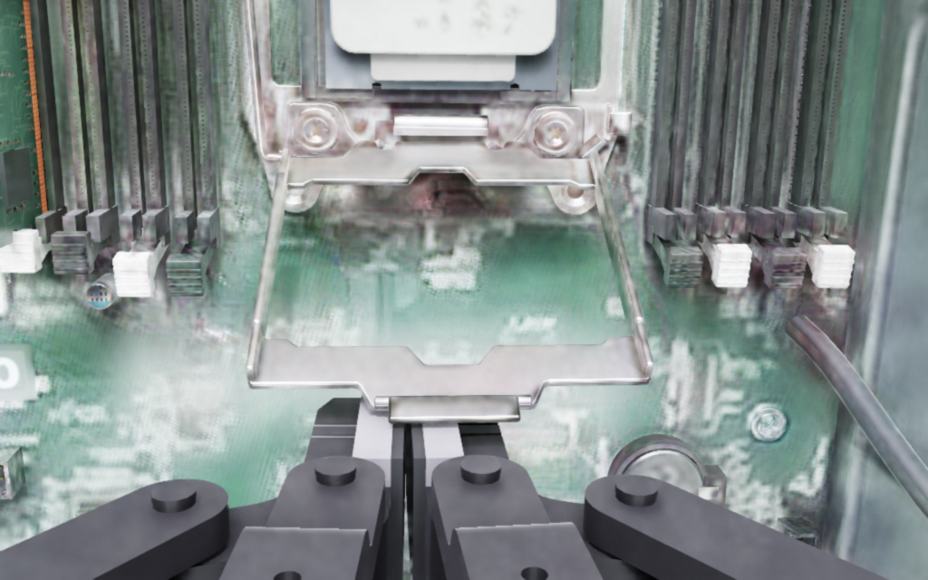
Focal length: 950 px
Q: How far forward is pixel (371, 130), measured from the fingertips along where the gripper points? Round it.
A: 5 cm.
Q: Given the gripper's current pointing direction, how far ahead of the fingertips is pixel (669, 376)? Round it.
A: 5 cm.
Q: For alignment with pixel (371, 130), how should the TCP move across and up or down in its own frame? Round it.
A: Left by 1 cm, up by 5 cm.
Q: how far ahead of the gripper tips is pixel (853, 361) along its axis
Round it.
A: 5 cm.
